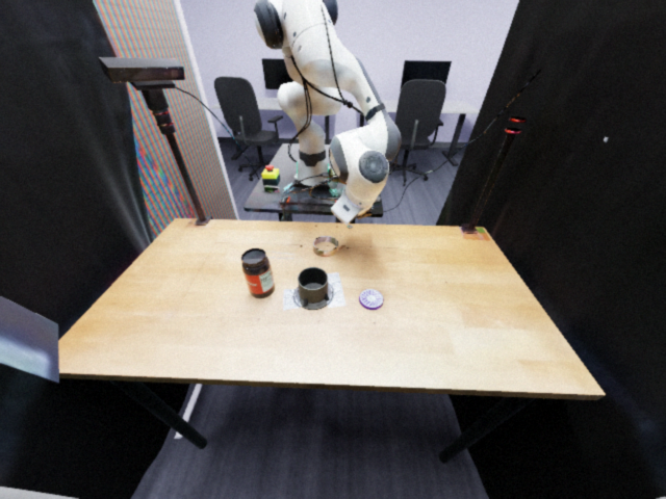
What's the depth to the dark container near (260, 284)? 64.1 centimetres
Please tell me the depth of the spot at (59, 455) as seen from the camera. 63.4 centimetres
Roughly how much farther back than the spot at (305, 309) is the spot at (481, 478)? 37.5 centimetres
Can you tell how far the black round holder near (315, 291) is from the camera? 63.0 centimetres
Which one is less deep in the scene, the spot at (164, 99) or the spot at (291, 486)? the spot at (164, 99)
